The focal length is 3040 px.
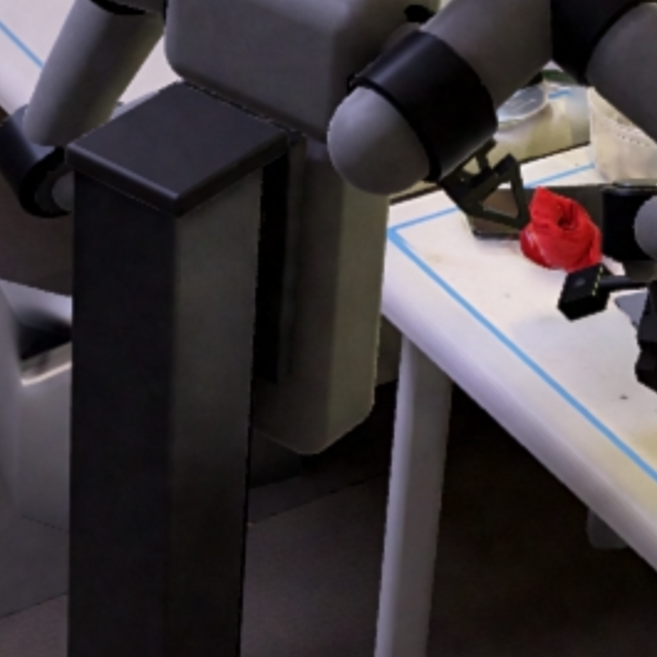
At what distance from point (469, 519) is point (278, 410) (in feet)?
4.842

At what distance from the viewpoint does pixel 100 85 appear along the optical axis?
2.482 m

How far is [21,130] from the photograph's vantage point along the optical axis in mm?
2539

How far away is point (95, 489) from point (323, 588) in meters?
1.383

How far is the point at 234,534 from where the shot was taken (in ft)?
7.904

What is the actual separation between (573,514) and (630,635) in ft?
0.776

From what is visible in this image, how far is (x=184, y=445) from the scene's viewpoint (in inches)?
90.22

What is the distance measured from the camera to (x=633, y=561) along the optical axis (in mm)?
3788

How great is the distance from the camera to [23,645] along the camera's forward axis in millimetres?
3599

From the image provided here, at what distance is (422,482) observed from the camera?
319.4cm

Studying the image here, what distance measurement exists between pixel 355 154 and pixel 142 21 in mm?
368

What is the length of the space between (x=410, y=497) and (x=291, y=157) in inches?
40.25

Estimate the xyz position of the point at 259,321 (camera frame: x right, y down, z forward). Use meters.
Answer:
(-0.053, -0.006, 2.332)

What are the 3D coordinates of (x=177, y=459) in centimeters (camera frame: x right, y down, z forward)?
(-11.3, 9.9, 229.2)

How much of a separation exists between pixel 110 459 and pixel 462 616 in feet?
4.657

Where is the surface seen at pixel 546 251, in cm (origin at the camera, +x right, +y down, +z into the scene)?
(21.6, -7.6, 299.9)

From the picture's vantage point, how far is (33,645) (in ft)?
11.811

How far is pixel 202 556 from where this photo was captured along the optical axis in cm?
238.2
